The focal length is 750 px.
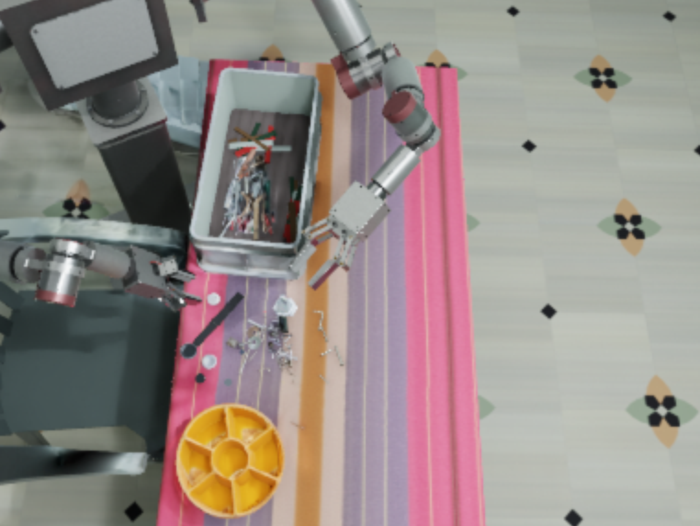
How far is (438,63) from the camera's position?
2757mm

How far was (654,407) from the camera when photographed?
2.27m

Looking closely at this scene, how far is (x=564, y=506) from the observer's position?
7.019 ft

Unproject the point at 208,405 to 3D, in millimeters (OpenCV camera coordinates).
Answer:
(-291, 292, 1552)

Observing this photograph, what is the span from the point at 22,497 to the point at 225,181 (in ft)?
3.58

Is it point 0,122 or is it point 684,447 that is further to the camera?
point 0,122

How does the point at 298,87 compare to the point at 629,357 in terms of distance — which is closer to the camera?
the point at 298,87

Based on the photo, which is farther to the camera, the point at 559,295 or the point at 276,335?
the point at 559,295

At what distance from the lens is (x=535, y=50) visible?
2804mm

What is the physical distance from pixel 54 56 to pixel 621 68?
2.14 m

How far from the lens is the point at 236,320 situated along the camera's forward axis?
1630 millimetres

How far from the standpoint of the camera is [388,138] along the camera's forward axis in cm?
184.1

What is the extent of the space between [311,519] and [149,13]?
1003 millimetres

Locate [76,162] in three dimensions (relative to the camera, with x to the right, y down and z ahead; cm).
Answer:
(-92.2, -33.7, 251.0)

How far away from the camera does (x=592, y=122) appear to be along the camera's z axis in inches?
105.63

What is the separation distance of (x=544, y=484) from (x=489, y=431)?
20.6cm

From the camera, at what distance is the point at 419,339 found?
163.5 cm
